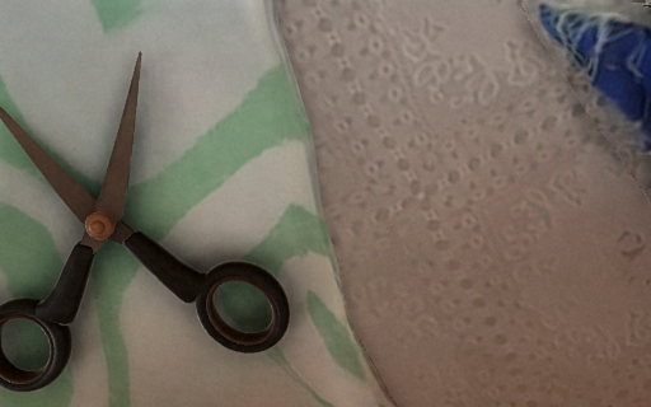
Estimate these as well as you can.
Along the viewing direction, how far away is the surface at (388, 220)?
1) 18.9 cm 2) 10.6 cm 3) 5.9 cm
1) 18.9 cm
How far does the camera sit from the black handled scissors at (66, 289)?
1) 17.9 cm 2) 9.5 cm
1) 17.9 cm
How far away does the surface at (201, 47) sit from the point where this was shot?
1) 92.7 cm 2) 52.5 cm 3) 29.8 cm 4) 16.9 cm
4) 16.9 cm
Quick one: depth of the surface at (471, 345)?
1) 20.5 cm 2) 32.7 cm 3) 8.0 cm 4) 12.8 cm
1) 20.5 cm
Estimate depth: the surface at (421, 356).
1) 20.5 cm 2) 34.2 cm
1) 20.5 cm
